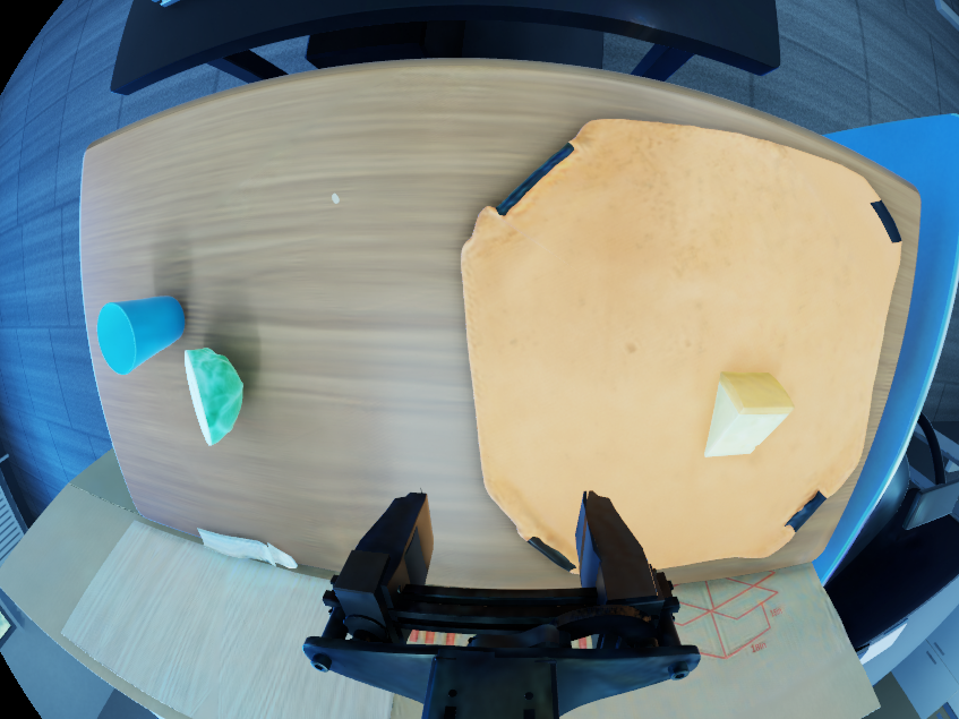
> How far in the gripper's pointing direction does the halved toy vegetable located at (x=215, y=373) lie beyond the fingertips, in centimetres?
Close to 5.2 centimetres.
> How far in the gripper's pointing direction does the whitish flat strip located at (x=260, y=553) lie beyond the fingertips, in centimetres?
Close to 8.6 centimetres.
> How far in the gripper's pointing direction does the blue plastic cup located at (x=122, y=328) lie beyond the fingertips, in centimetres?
Close to 5.3 centimetres.
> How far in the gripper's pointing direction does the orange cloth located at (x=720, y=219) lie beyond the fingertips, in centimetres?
Close to 9.4 centimetres.
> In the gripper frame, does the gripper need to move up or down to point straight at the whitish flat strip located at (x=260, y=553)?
Move down.
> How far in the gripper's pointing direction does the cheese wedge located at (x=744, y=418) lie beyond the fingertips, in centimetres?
Close to 6.8 centimetres.
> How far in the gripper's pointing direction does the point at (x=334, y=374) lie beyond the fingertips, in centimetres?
Close to 9.1 centimetres.
